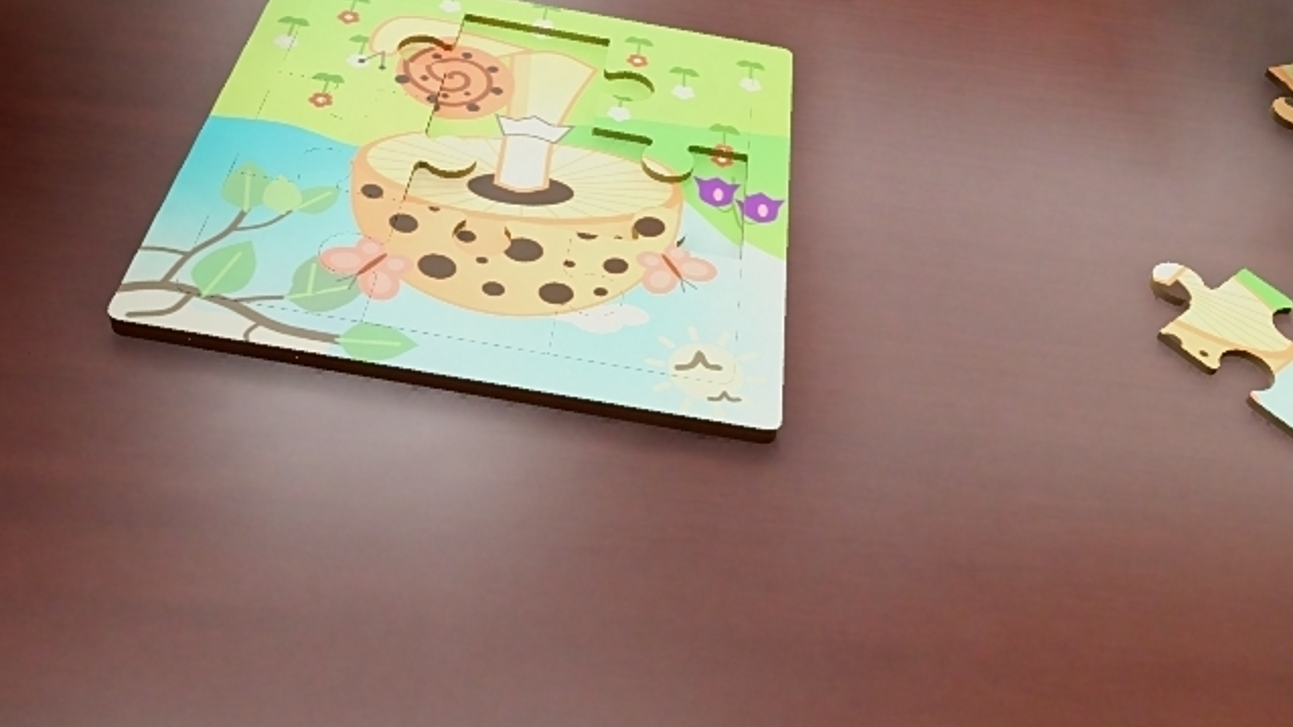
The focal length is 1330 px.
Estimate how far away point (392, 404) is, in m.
0.280
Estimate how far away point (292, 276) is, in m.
0.292
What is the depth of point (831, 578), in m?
0.265
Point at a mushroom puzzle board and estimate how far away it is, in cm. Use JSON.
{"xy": [525, 118], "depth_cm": 34.5}
